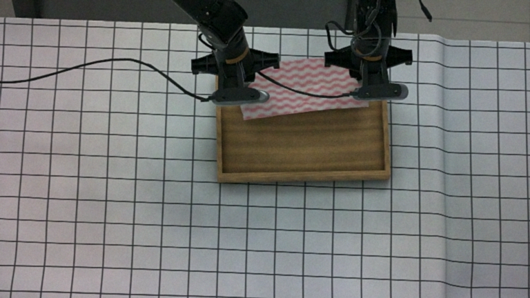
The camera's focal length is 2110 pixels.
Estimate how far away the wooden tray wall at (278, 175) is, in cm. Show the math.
Real size ≈ 29.0 cm
Edges: (217, 177), (390, 174)
Size in pixels = √((390 − 217)² + (177 − 174)²) = 173 px
Distance = focal length × real size / size in pixels = 2110 × 29.0 / 173 = 353.7 cm
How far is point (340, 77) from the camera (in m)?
3.561
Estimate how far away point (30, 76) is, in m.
3.602
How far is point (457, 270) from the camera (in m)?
3.515
